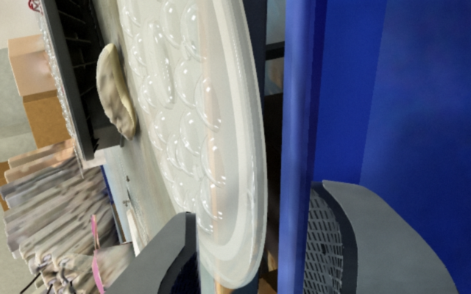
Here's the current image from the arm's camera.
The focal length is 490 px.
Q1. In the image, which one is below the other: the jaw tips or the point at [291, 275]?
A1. the point at [291, 275]

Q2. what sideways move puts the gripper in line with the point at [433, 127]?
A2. 62 millimetres right

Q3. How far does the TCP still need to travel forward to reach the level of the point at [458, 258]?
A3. 68 millimetres

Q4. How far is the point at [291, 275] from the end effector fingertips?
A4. 73 millimetres

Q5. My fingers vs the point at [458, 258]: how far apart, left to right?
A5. 98 millimetres right

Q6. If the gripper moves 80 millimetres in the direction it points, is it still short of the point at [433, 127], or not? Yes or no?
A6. no

